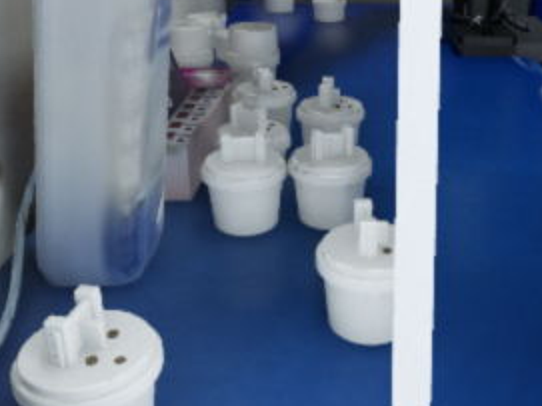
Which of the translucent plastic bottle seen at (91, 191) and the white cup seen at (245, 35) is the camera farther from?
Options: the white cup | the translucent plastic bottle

the white cup

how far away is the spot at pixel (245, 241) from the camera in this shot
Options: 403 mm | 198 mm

403 mm

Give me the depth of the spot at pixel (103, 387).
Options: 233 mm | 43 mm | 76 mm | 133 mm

233 mm

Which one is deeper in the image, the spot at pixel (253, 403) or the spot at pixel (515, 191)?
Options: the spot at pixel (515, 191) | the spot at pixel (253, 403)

the spot at pixel (515, 191)

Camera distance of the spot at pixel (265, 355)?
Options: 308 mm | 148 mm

308 mm

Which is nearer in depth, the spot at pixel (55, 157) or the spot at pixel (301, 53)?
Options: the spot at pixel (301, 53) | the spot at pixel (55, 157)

the spot at pixel (55, 157)

